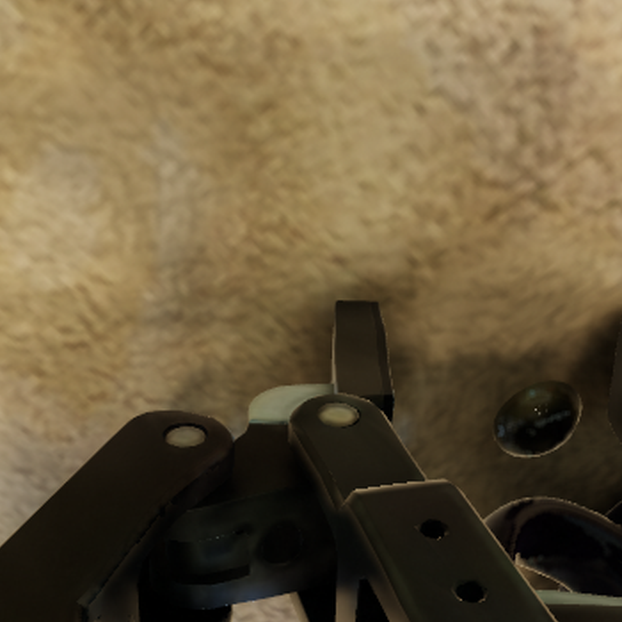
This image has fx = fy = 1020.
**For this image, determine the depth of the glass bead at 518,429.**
Maybe 174 mm.

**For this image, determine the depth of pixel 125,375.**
Maybe 174 mm.

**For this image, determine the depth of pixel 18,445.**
Maybe 183 mm.

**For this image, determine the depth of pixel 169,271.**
Maybe 163 mm.

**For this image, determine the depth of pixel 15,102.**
Maybe 146 mm.

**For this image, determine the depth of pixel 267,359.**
Maybe 171 mm.

